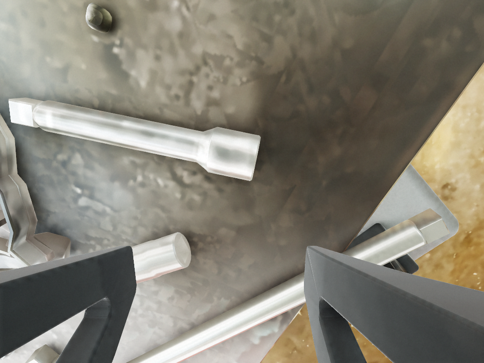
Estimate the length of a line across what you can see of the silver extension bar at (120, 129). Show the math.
Real size ≈ 12.9 cm
Edge pixels: (9, 107), (256, 158)
Apparent size = √((256 - 9)² + (158 - 107)²) = 252 px
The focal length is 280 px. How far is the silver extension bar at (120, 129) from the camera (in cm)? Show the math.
Distance = focal length × real size / apparent size = 280 × 12.9 / 252 = 14.3 cm
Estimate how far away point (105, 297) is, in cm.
6.1
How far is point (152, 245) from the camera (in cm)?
16.7
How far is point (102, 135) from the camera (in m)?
0.140
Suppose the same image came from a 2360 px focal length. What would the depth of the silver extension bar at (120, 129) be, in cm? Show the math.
Distance = focal length × real size / apparent size = 2360 × 12.9 / 252 = 120.8 cm
